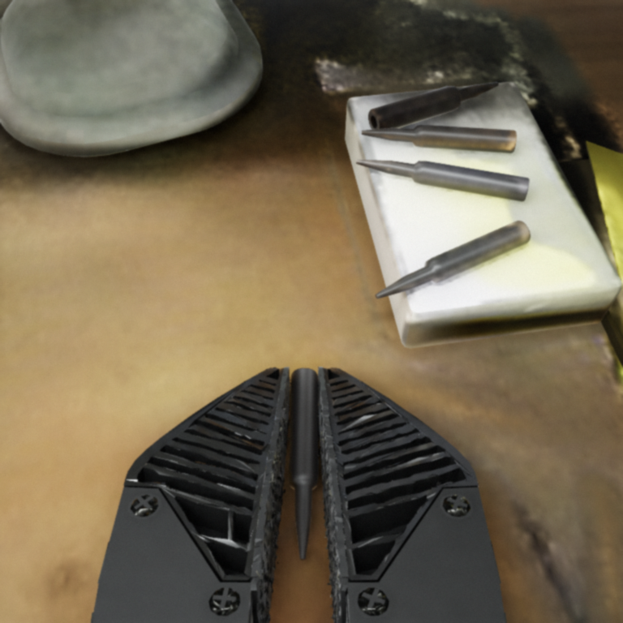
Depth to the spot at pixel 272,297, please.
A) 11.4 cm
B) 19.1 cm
B) 19.1 cm
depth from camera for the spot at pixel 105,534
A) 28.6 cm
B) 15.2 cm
B) 15.2 cm
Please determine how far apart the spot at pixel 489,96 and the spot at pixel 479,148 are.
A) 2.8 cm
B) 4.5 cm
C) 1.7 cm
A) 2.8 cm
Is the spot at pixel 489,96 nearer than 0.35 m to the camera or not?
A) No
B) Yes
B) Yes
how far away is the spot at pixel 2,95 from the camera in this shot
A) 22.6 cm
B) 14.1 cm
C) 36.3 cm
A) 22.6 cm
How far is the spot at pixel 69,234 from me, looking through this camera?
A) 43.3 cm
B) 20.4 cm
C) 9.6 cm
B) 20.4 cm
